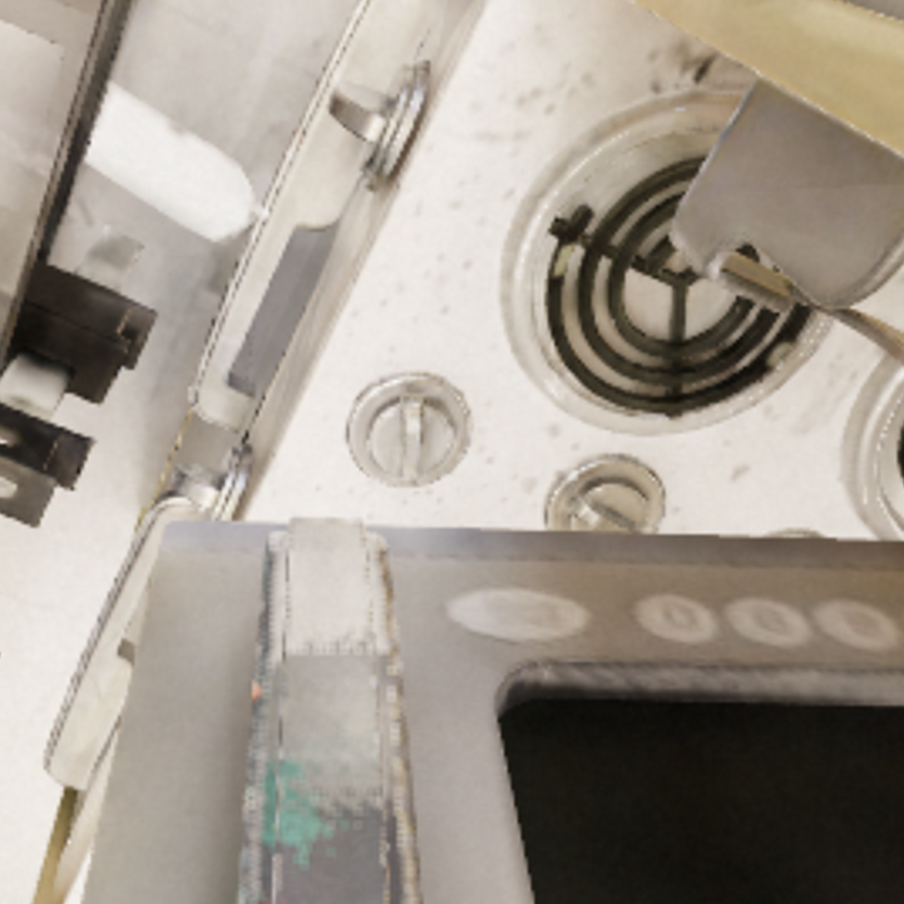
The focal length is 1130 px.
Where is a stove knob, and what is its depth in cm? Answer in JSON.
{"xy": [411, 441], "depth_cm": 45.9}
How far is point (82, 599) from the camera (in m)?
1.211
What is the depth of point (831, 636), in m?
0.202
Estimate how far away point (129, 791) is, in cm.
16.5
